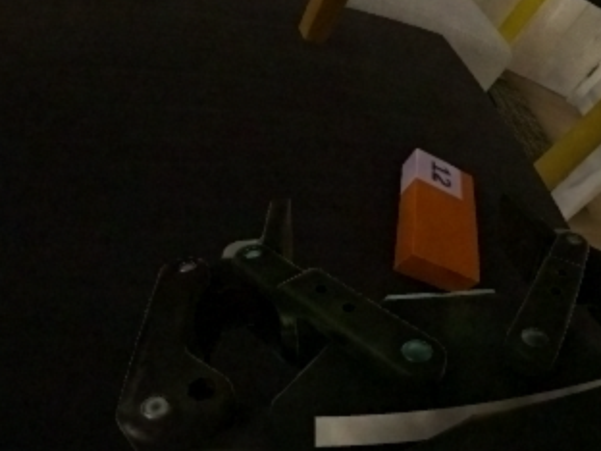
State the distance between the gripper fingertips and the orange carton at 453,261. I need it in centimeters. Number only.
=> 9.1
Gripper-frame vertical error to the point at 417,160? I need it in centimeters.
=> down 2.1
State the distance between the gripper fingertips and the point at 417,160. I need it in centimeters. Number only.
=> 12.1
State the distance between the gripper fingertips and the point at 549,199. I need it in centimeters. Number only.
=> 29.6
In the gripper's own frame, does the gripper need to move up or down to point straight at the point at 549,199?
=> down
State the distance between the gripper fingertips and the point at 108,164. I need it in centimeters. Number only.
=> 15.9
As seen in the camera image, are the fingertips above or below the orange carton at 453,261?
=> above
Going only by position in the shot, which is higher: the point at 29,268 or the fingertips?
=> the fingertips
